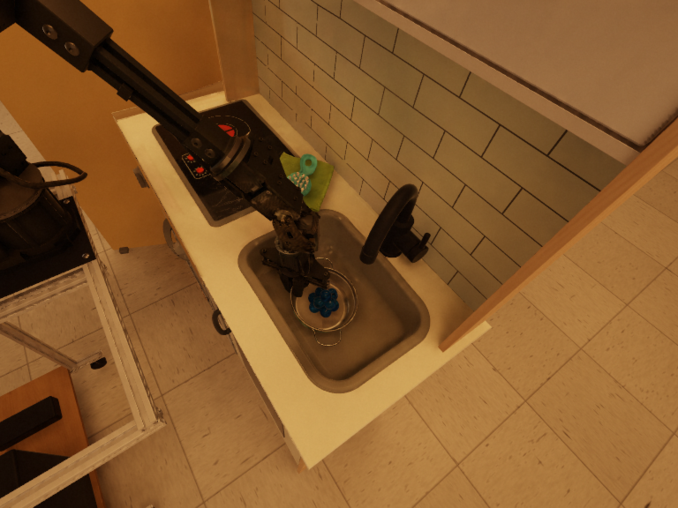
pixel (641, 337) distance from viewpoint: 1275 mm
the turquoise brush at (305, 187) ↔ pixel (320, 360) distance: 255 mm
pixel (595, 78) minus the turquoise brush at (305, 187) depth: -324 mm
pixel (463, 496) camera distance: 926 mm
